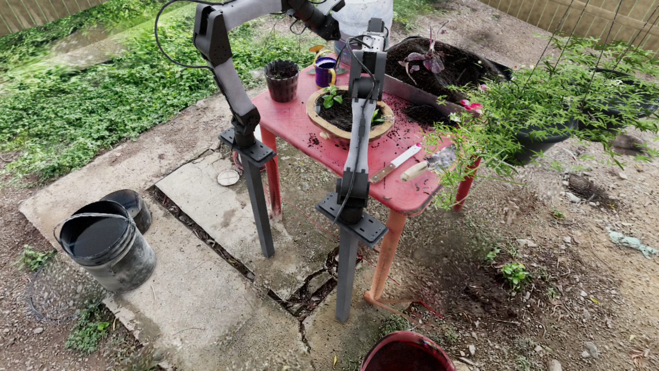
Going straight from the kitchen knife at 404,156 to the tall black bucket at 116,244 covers 117 centimeters.
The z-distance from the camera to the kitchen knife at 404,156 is 127 centimeters.
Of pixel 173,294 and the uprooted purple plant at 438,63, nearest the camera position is the uprooted purple plant at 438,63.
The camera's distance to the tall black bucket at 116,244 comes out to 151 centimeters.
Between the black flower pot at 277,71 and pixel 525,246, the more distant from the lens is pixel 525,246.
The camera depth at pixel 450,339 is 156 centimeters.
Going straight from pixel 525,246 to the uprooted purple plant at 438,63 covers 106 centimeters.
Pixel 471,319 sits 163 centimeters from the camera.
